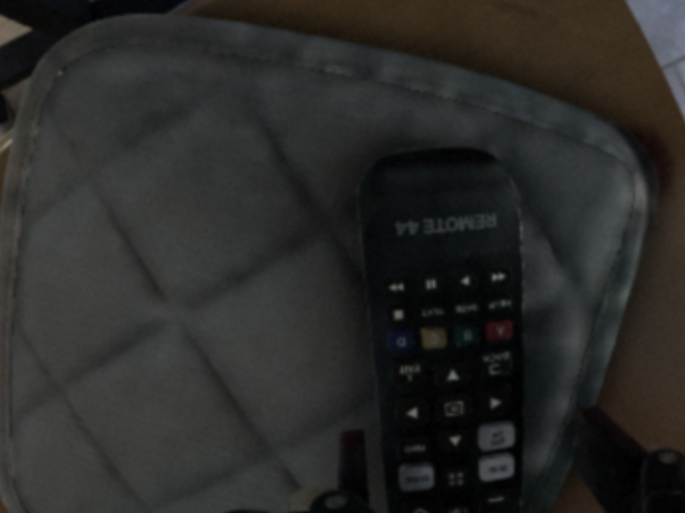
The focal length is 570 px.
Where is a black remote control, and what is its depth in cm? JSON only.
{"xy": [447, 311], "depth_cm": 14.6}
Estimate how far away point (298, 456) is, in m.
0.18
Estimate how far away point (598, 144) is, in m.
0.16
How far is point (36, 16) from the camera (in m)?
0.66
